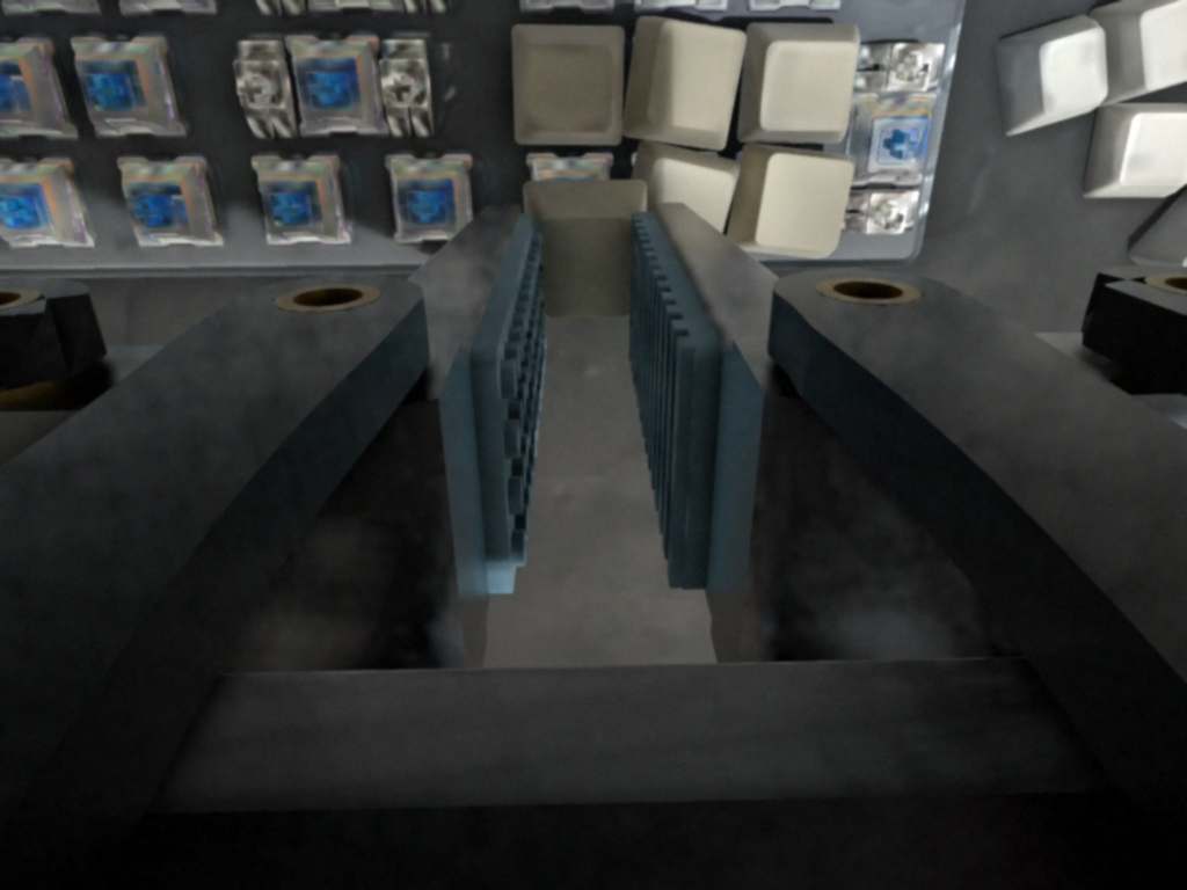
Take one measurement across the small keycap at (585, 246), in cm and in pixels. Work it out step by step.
Real size: about 2.1 cm
Endpoints: (584, 179), (587, 317)
Apparent size = sqrt((587 - 584)^2 + (317 - 179)^2) = 138 px
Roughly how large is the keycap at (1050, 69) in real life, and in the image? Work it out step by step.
Real size: about 1.9 cm
Endpoints: (1038, 28), (1065, 119)
Apparent size = sqrt((1065 - 1038)^2 + (119 - 28)^2) = 95 px
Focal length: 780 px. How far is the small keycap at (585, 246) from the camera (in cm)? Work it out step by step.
Depth = focal length * real size / apparent size = 780 * 2.1 / 138 = 11.9 cm
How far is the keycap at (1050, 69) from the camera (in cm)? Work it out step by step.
Depth = focal length * real size / apparent size = 780 * 1.9 / 95 = 15.6 cm
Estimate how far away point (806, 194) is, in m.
0.129
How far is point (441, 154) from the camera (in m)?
0.142
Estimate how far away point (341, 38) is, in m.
0.134
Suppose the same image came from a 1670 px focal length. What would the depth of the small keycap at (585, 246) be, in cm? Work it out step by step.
Depth = focal length * real size / apparent size = 1670 * 2.1 / 138 = 25.4 cm
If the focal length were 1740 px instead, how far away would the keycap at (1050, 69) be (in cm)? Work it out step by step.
Depth = focal length * real size / apparent size = 1740 * 1.9 / 95 = 34.8 cm
